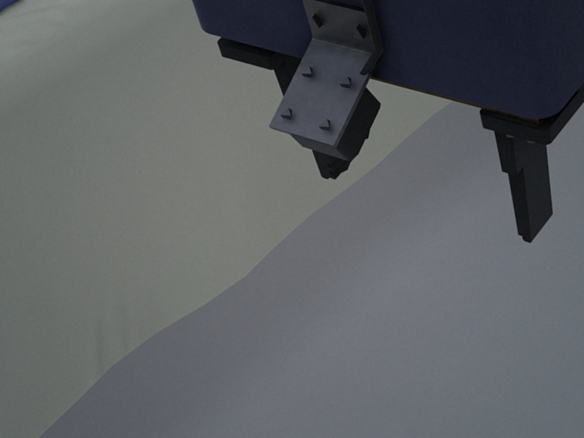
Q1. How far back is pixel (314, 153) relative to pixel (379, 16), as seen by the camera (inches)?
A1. 4.2

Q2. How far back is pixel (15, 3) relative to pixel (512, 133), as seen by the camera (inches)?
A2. 20.2

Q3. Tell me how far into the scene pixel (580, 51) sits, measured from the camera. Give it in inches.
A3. 19.9

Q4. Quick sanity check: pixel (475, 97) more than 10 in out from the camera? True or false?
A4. True

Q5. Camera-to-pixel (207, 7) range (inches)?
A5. 22.5

